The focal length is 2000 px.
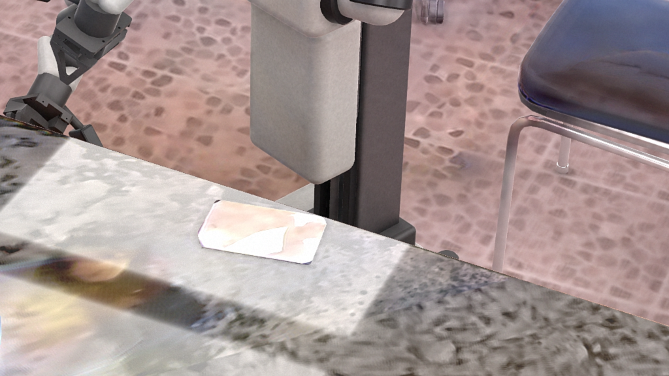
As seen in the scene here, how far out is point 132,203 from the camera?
2588 millimetres

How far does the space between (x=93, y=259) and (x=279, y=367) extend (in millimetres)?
305

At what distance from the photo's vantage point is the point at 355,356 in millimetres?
2360

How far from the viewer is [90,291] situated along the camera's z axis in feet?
8.010

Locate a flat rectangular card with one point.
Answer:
(266, 226)

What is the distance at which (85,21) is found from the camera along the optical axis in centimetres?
267.1

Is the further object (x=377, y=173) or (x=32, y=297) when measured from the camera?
(x=377, y=173)

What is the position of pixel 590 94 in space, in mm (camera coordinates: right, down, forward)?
(431, -157, 3379)

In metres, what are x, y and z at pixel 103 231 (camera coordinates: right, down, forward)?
(-0.292, 0.055, 2.539)

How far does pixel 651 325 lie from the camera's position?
242.3 cm

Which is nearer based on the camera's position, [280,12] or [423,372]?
[423,372]

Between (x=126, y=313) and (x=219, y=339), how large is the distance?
0.402 feet

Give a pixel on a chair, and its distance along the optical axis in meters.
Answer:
[626, 74], 3.421 meters

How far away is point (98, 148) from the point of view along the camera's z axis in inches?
105.75

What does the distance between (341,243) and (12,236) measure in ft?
1.361

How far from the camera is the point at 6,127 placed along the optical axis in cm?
271.9

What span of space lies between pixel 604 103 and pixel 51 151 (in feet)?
3.567

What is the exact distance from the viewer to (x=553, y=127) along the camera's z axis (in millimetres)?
3425

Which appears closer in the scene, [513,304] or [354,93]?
[513,304]
